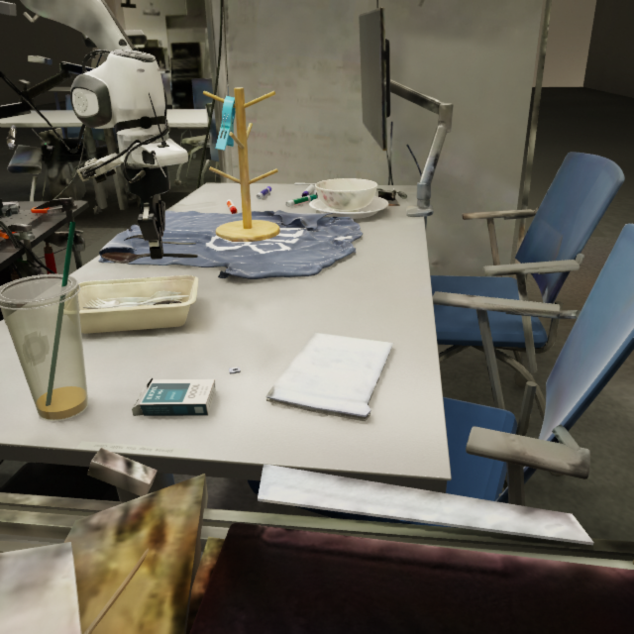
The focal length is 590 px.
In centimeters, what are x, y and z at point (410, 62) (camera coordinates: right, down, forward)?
(37.6, -102.1, 238.7)

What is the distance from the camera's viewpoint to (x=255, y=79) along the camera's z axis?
2.494m

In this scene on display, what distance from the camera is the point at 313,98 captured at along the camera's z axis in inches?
98.14

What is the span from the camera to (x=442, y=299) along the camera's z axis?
128.6 centimetres

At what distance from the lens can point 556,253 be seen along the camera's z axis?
1717 mm

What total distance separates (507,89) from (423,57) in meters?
0.361

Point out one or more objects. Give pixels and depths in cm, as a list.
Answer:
- cream tray (87, 293): 108.1 cm
- blue chair (581, 179): 173.4 cm
- plastic cup (57, 378): 73.7 cm
- white bowl (339, 201): 162.9 cm

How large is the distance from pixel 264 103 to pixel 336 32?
407 mm

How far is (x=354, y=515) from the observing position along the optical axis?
1030 mm

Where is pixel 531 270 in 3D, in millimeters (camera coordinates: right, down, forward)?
(535, -115, 1482)

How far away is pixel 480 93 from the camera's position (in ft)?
7.867

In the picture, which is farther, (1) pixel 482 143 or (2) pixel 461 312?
(1) pixel 482 143

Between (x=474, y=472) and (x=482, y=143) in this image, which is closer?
(x=474, y=472)

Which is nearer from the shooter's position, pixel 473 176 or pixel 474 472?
pixel 474 472

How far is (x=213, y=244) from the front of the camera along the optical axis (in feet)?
4.713

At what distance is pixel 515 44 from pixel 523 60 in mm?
71

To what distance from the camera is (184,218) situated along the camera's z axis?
1.664m

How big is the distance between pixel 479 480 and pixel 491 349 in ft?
1.099
